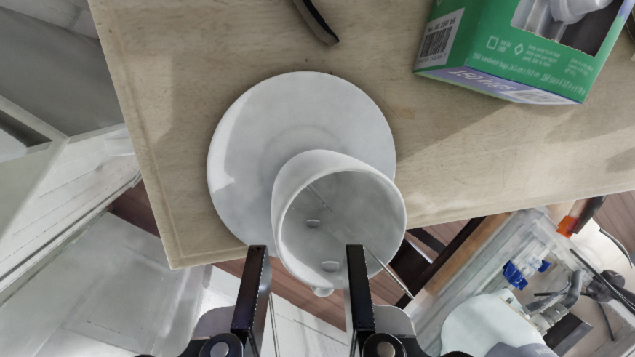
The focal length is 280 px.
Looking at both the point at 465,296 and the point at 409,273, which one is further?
the point at 409,273

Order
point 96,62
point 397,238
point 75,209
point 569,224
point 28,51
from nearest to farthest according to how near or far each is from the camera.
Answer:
point 397,238 → point 28,51 → point 569,224 → point 75,209 → point 96,62

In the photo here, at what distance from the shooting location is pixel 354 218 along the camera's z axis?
0.867 feet

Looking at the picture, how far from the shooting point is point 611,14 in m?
0.25

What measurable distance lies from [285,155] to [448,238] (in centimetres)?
150.2

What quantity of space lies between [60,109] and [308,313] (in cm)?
139.9

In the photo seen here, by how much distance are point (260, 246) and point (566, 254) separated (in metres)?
0.68

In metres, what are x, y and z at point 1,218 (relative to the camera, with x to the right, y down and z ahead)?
(-0.350, 0.046, 0.305)

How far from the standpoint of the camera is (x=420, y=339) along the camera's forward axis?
1.764 feet

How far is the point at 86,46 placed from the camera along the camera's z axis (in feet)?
2.31

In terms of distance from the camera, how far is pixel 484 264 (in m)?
0.54

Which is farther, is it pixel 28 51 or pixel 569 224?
pixel 569 224

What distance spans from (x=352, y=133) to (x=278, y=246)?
5.77 inches

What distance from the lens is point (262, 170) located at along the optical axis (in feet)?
0.91

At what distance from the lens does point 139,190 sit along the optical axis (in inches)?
44.09

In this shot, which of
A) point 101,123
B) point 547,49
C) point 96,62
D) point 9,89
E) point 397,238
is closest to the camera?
point 397,238

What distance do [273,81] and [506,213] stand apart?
50.7 centimetres

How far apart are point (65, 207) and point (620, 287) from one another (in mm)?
1073

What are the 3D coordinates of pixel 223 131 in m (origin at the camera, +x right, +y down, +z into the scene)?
(-0.080, -0.038, 0.245)

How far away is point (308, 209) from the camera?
29.2 centimetres

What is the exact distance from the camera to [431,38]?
0.27 meters

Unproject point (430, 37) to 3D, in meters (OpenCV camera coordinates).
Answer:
(0.100, -0.124, 0.271)

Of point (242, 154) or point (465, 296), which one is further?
point (465, 296)
